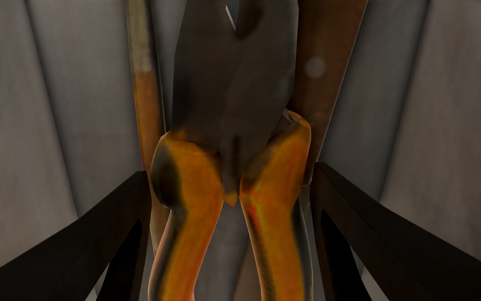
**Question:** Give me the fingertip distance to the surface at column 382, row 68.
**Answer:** About 6.6cm.

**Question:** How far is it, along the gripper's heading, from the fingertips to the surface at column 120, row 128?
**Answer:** About 3.3cm.

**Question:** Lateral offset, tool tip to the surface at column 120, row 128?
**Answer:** Left by 4.3cm.

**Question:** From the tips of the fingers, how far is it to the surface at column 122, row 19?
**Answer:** About 6.5cm.

